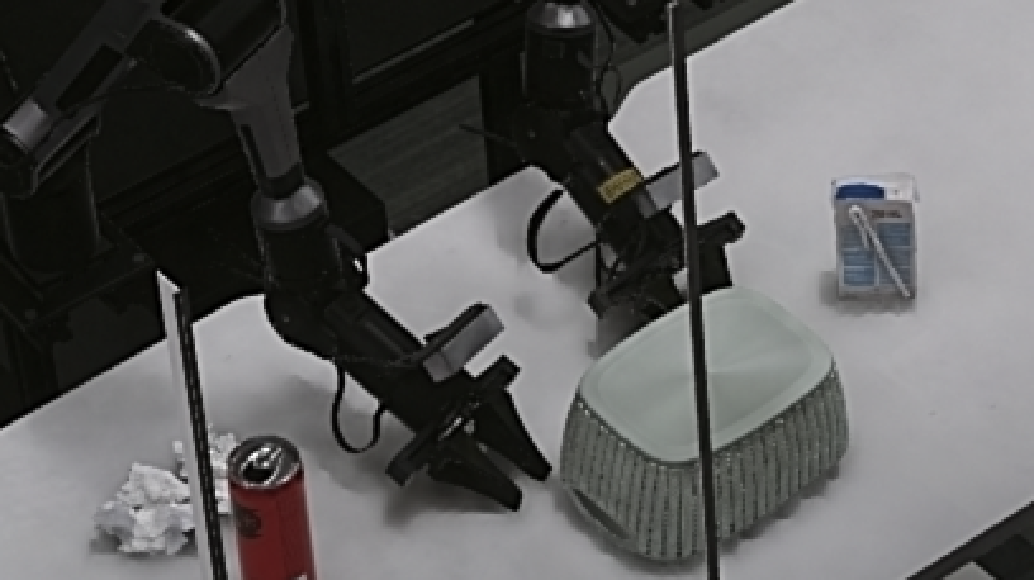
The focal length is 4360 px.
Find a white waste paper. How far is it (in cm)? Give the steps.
Position in the image: (138, 535)
Opposite edges: (96, 526), (187, 530)
Apparent span = sqrt((187 - 96)^2 + (530 - 526)^2) = 91 px
Real span: about 7.2 cm
Depth = focal length * real span / apparent span = 4360 * 7.2 / 91 = 345.0 cm
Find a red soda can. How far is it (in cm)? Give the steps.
Position in the image: (249, 464)
Opposite edges: (233, 534), (310, 524)
Apparent span = sqrt((310 - 233)^2 + (534 - 524)^2) = 78 px
Real span: about 5.7 cm
Depth = focal length * real span / apparent span = 4360 * 5.7 / 78 = 318.6 cm
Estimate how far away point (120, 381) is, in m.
3.50
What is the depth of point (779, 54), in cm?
374.9
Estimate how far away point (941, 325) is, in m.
3.48
